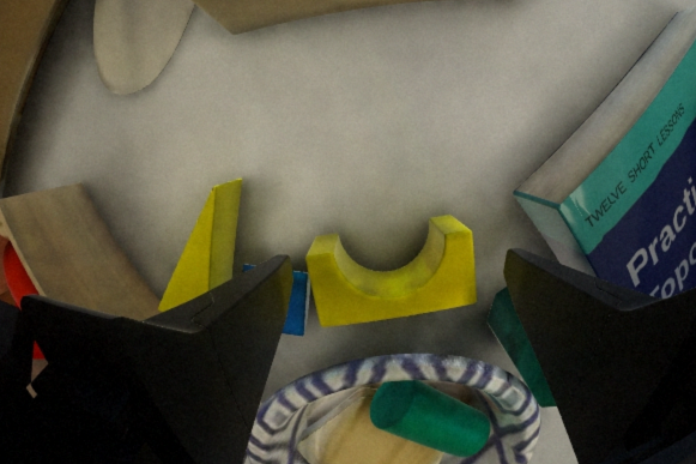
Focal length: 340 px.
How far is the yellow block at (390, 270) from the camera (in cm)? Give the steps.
Actual size ≈ 6.0 cm
Edge pixels: (311, 284), (474, 257)
Size in pixels = sqrt((474 - 311)^2 + (284 - 257)^2) = 165 px
Depth = focal length * actual size / size in pixels = 340 * 6.0 / 165 = 12.4 cm
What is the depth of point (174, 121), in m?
0.139
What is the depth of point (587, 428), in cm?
5.5
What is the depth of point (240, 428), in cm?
6.2
